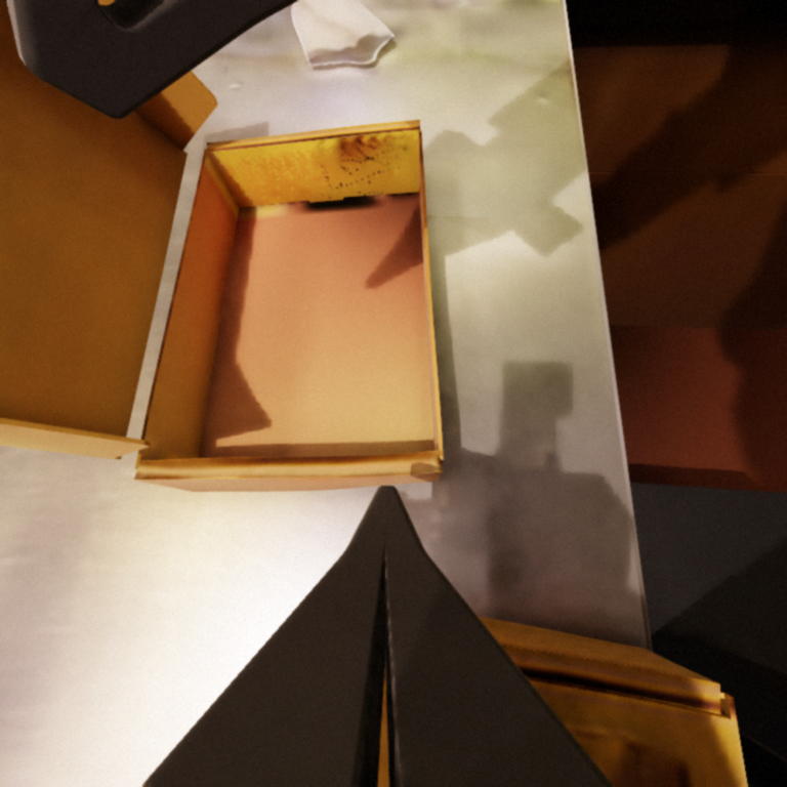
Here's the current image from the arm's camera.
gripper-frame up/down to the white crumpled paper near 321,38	175 millimeters up
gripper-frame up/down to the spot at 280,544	67 millimeters down
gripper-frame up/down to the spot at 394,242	49 millimeters up
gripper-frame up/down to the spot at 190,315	23 millimeters up
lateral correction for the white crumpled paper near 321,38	left
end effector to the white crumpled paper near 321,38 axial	297 millimeters
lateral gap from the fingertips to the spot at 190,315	100 millimeters to the left
